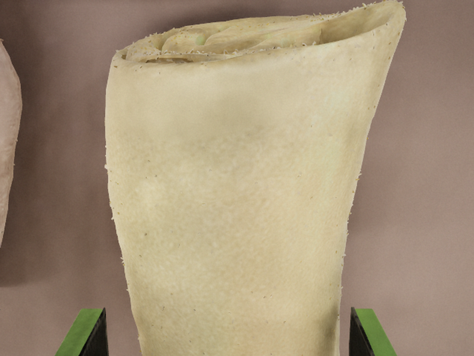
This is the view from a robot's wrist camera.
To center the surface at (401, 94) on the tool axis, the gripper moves 75 millimeters to the right and 76 millimeters up.
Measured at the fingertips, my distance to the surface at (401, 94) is 121 millimeters.
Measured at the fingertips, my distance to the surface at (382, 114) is 111 millimeters.
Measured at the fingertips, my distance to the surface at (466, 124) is 140 millimeters.
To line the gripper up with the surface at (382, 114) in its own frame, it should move 68 millimeters to the right and 67 millimeters up.
